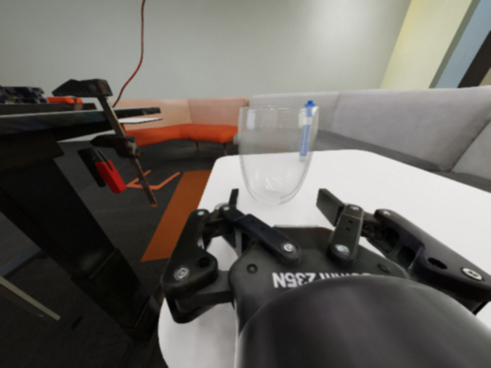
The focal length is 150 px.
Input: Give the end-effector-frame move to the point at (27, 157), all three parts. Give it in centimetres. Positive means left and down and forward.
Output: 34.5, -2.9, 4.6
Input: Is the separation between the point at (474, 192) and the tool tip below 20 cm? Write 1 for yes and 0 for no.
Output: 0
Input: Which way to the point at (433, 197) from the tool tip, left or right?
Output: right
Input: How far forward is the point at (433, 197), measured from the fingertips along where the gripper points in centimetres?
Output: 2.8
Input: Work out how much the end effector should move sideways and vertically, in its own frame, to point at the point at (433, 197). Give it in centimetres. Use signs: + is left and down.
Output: -22.5, 2.1
